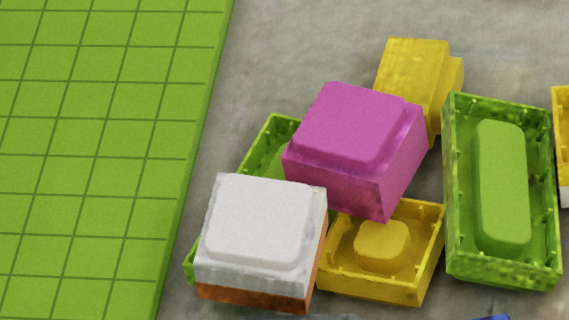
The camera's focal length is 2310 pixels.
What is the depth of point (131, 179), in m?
0.712
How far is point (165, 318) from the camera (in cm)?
68.4
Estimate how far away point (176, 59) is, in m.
0.743
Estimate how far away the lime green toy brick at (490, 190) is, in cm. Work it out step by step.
Physical size: about 3.3 cm
Edges: (443, 192), (556, 189)
Size in the image = sqrt((556 - 443)^2 + (192 - 189)^2) = 113 px
Depth = focal length * physical size / size in the image = 2310 * 3.3 / 113 = 67.5 cm
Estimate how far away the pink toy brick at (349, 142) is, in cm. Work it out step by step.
Physical size: about 3.7 cm
Edges: (304, 117), (412, 178)
Size in the image = sqrt((412 - 304)^2 + (178 - 117)^2) = 124 px
Depth = focal length * physical size / size in the image = 2310 * 3.7 / 124 = 68.9 cm
